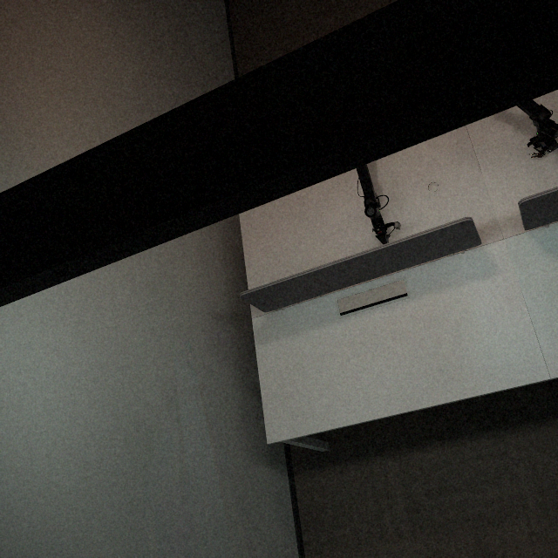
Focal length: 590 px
Question: How far apart, point to point, are the cable hatch lid seen at (x=378, y=295) and the surface at (x=147, y=305) (feet)?
Answer: 3.8 feet.

Question: How far apart, point to point, are the surface at (x=432, y=22) and the surface at (x=244, y=541) (feet)?
Answer: 8.8 feet.

Question: How far apart, point to point, are the surface at (x=303, y=556) and the surface at (x=437, y=420) (feet)?
Answer: 3.7 feet.

Question: How far apart, point to point, are the surface at (x=30, y=334) and the surface at (x=64, y=520) (feet)?
Answer: 2.2 feet.

Question: How far is the surface at (x=437, y=420) from me, looking through this camera (feet)?
Answer: 11.3 feet.

Question: What distance is the surface at (x=303, y=556) from the camera at (feet)?
Answer: 11.5 feet.

Question: Which has more distance from the camera: the surface at (x=432, y=22) or the surface at (x=244, y=541)?
Answer: The surface at (x=244, y=541).

